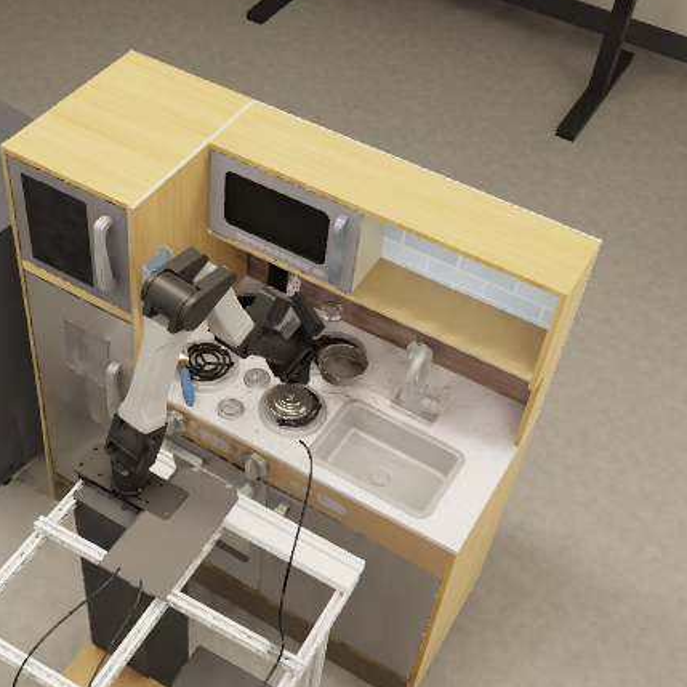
Query: From this vantage point, how far off is the silver metal lid at (297,402)? I need it in cm. No need to be exact. Format: JSON
Result: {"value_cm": 207}
Query: Where along the depth axis is the freezer door at (85,249), counting from the camera? I need it in cm. No need to be exact. Format: JSON
Result: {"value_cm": 192}
Query: Give me the depth of the microwave at (325,233). I need it in cm. No need to be exact. Format: JSON
Result: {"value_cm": 193}
Query: What's the distance to the silver metal pot at (335,357) from the camera position? I need it in cm. No need to be exact. Format: JSON
Result: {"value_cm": 216}
